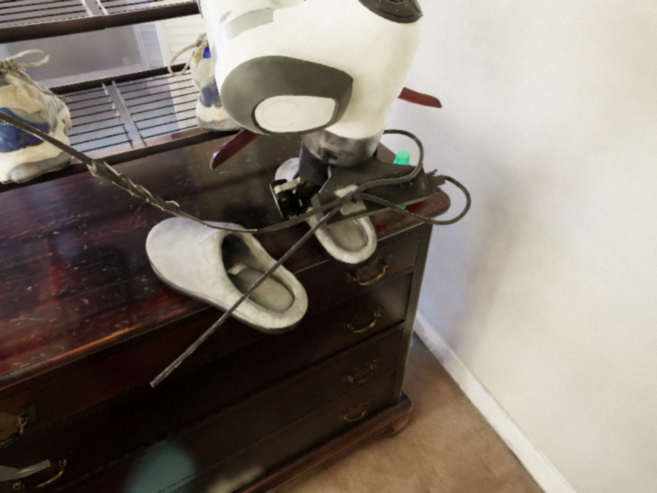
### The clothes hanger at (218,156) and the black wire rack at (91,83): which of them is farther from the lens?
the black wire rack

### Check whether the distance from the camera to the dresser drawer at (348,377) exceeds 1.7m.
no

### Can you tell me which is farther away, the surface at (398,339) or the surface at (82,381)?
the surface at (398,339)

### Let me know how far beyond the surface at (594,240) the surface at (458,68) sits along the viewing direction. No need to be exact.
0.17m

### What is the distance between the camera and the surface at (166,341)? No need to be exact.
0.66m

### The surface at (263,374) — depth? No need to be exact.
0.85m

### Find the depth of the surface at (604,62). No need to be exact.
0.74m

